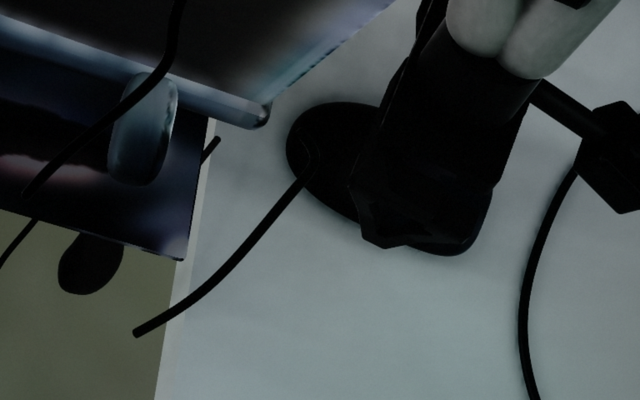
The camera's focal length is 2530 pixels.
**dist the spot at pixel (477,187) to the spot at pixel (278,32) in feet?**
0.7

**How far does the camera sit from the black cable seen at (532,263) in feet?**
4.6

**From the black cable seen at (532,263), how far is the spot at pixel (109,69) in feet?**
1.1

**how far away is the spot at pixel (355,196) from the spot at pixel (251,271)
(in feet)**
0.3

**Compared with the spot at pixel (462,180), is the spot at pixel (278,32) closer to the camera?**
yes

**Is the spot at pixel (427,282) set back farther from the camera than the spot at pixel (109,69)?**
yes

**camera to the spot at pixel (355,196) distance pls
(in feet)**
4.2

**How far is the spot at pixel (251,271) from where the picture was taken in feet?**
4.3

